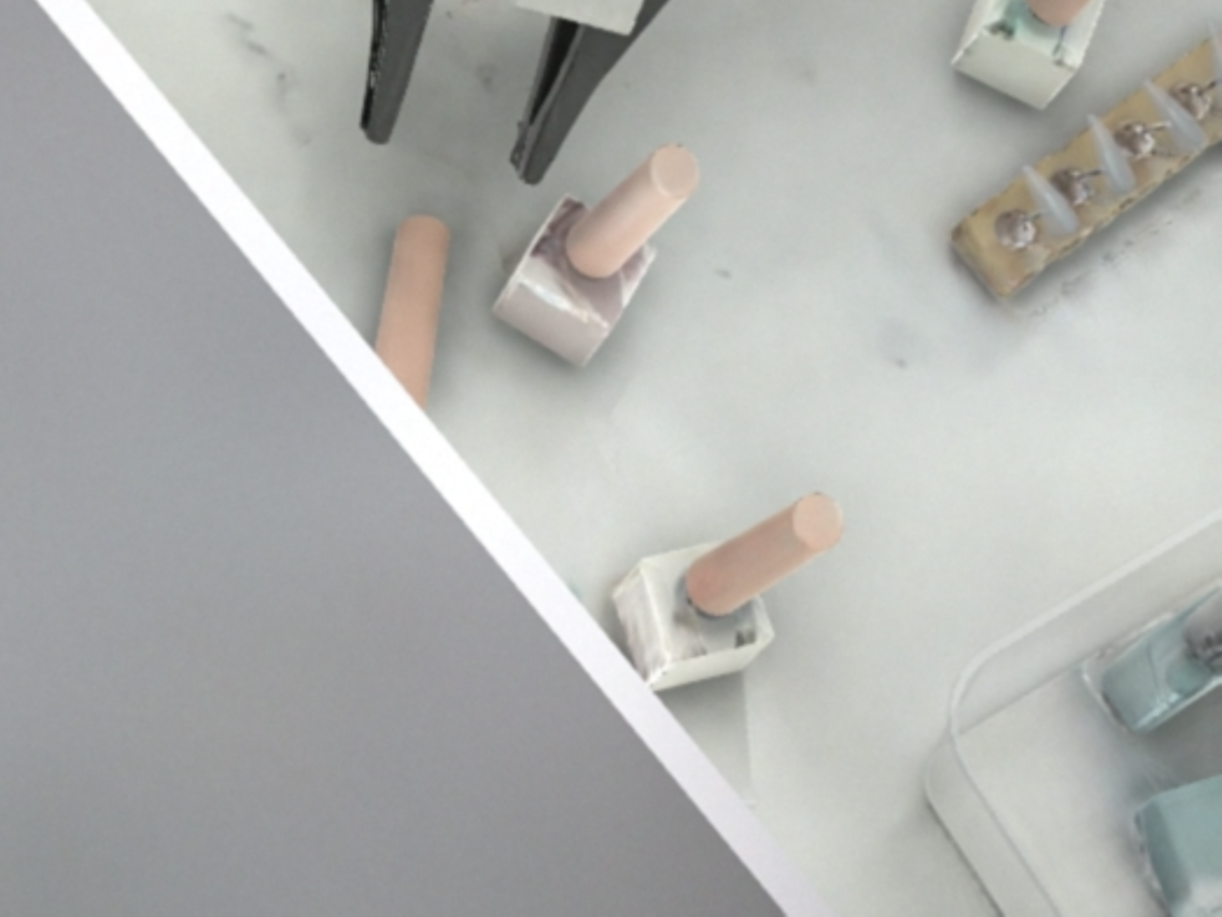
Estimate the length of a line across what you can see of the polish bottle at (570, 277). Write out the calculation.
True size ≈ 2.8 cm
Edges: (527, 251), (622, 310)
Apparent size = √((622 − 527)² + (310 − 251)²) = 112 px
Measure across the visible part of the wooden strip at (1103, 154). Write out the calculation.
True size ≈ 2.4 cm
Edges: (1083, 130), (1140, 199)
Apparent size = √((1140 − 1083)² + (199 − 130)²) = 89 px
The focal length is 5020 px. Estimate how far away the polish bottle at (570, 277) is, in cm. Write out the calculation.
Depth = focal length × true size / apparent size = 5020 × 2.8 / 112 = 125.5 cm
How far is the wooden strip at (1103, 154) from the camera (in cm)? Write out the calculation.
Depth = focal length × true size / apparent size = 5020 × 2.4 / 89 = 135.4 cm
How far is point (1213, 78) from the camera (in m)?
1.350
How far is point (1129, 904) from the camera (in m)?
1.265
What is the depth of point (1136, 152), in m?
1.333
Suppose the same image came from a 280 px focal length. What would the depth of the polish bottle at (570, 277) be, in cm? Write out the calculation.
Depth = focal length × true size / apparent size = 280 × 2.8 / 112 = 7.0 cm
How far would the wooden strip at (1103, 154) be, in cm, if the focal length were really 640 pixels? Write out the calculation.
Depth = focal length × true size / apparent size = 640 × 2.4 / 89 = 17.3 cm
